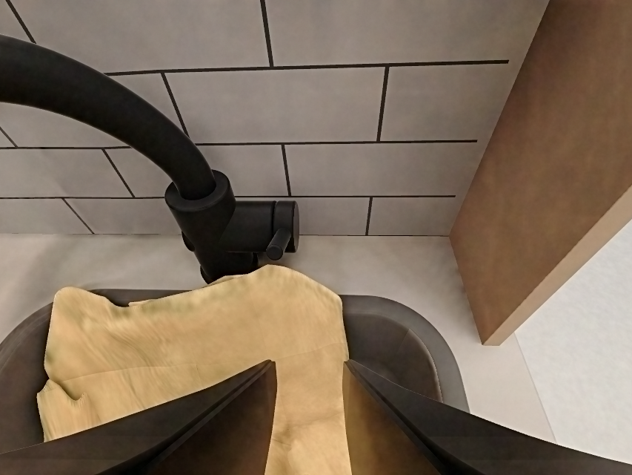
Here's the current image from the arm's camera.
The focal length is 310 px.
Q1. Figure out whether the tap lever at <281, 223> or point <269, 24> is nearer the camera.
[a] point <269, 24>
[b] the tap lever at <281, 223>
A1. a

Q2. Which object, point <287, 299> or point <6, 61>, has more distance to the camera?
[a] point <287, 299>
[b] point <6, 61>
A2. a

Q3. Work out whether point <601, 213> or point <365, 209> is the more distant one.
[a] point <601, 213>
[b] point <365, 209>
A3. b

